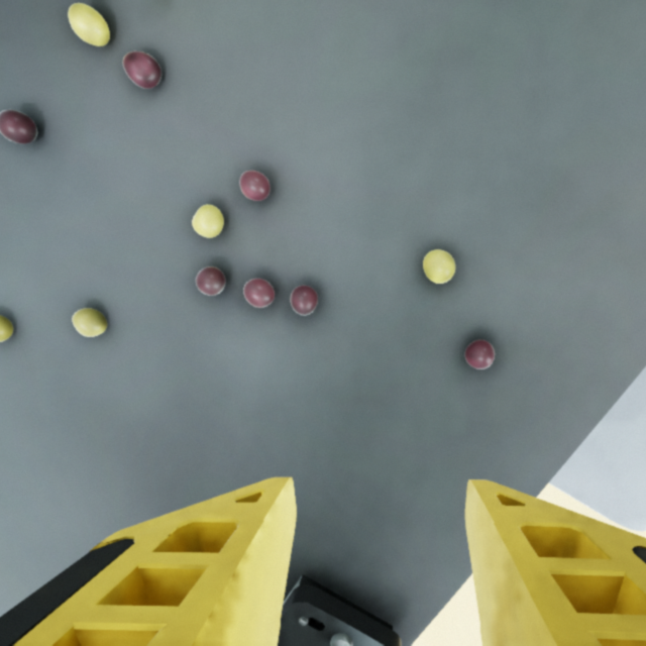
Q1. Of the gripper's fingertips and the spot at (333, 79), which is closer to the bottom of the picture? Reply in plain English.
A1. The gripper's fingertips are nearer the bottom of the picture than the spot at (333, 79).

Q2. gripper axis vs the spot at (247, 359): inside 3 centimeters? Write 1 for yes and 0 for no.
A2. 0

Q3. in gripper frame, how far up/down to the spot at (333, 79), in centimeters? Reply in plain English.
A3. You'd move 11.7 centimeters up.

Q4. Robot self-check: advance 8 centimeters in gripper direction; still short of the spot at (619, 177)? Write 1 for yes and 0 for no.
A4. 1

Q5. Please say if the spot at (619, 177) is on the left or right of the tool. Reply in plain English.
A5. Going by the photo, right.

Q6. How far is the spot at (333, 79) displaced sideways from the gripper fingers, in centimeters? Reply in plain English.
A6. About 2.4 centimeters left, I think.

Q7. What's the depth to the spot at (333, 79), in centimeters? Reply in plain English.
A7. Somewhere near 16.0 centimeters.

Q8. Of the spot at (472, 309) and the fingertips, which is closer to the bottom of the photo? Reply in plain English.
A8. The fingertips are closer to the bottom edge than the spot at (472, 309).

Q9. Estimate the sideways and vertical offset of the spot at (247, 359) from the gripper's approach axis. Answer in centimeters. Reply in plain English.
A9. It's 7.1 centimeters left and 1.5 centimeters down.

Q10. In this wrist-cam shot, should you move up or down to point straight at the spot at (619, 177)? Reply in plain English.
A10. I'd say up.

